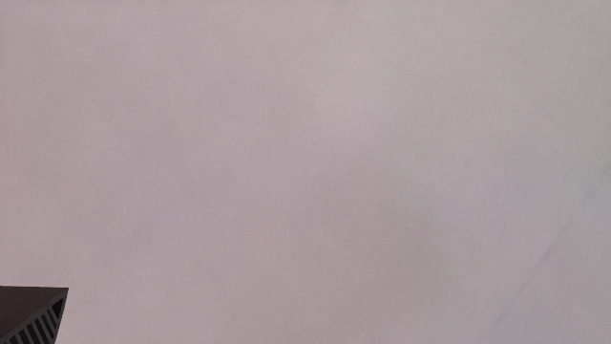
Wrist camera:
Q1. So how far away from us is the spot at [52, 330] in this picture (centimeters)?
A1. 15.0

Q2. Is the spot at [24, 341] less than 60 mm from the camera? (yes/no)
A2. no

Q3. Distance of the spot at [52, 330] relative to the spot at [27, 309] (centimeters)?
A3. 0.9

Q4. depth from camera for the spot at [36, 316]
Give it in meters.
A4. 0.144

